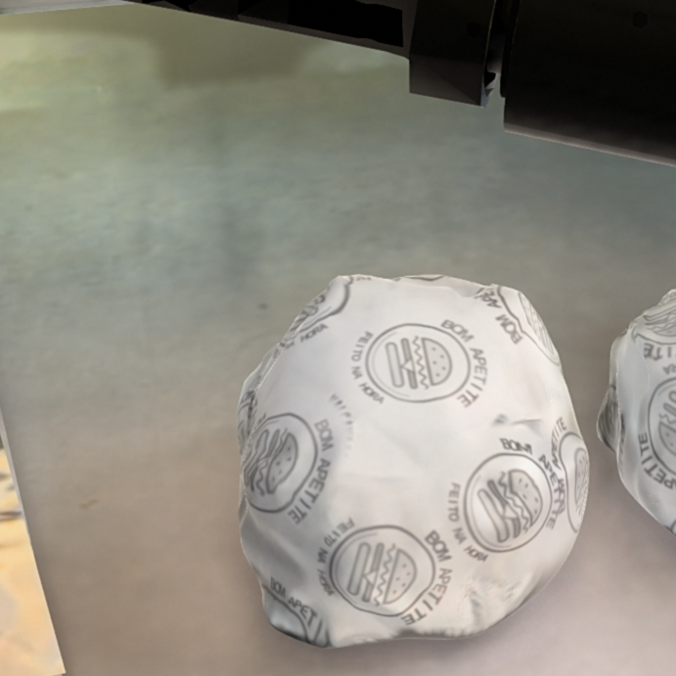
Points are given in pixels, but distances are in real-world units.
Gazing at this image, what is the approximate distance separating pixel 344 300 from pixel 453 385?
54mm

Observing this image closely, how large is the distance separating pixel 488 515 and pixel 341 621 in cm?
6.4

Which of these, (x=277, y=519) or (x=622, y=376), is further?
(x=622, y=376)

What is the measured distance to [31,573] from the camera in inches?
35.11

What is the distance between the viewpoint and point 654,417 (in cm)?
88.4

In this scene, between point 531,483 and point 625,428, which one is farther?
point 625,428

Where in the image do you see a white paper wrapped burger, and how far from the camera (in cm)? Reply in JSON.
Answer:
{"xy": [428, 394], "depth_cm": 84.7}

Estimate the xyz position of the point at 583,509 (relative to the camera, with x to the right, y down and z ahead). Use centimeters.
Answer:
(8.4, 5.9, 87.3)

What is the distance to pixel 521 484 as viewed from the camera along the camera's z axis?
0.837 meters

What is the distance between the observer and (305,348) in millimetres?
869

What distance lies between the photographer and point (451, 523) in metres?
0.831

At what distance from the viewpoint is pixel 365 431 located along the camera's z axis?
83.7cm

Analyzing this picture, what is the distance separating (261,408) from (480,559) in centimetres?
9.2

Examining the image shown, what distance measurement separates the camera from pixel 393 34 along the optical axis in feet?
2.200

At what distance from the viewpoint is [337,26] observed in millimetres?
672

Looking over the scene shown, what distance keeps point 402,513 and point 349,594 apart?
0.034 metres

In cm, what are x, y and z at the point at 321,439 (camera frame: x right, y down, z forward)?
(-0.5, 3.3, 84.0)
